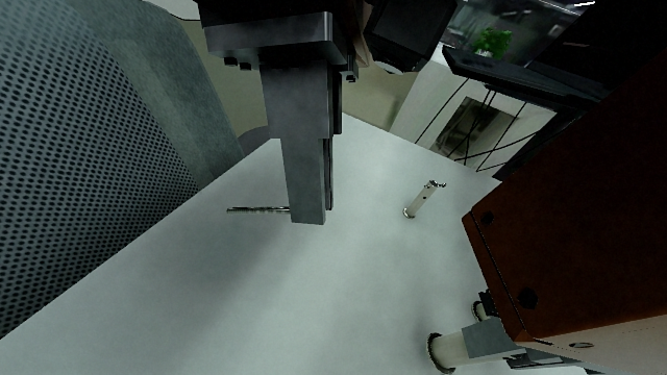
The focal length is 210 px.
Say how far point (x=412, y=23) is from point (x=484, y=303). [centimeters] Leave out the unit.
9.3

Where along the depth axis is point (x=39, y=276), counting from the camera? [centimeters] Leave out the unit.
17.4

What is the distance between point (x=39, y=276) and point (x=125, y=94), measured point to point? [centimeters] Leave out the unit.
17.0

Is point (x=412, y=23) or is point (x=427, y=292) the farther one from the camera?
point (x=427, y=292)

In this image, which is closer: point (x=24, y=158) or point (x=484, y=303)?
point (x=484, y=303)

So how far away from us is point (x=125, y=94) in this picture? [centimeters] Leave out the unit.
20.2

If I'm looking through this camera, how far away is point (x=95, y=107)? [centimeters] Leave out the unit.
18.7

